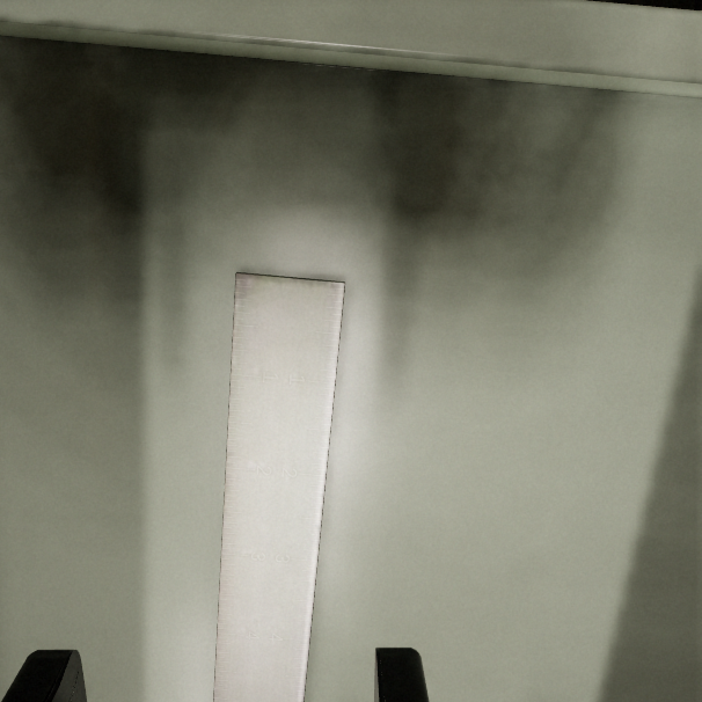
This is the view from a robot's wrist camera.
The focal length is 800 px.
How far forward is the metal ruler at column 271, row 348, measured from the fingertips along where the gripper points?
7.9 centimetres

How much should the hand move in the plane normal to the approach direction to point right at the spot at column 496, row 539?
right by 6.0 centimetres / down by 1.9 centimetres

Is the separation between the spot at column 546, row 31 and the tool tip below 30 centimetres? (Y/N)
Y

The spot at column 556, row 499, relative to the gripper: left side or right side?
right

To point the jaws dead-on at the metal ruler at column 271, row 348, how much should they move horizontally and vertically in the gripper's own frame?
right by 0.1 centimetres / up by 3.5 centimetres

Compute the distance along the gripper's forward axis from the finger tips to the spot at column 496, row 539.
8.4 centimetres

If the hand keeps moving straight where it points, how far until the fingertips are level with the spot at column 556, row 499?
8.3 centimetres

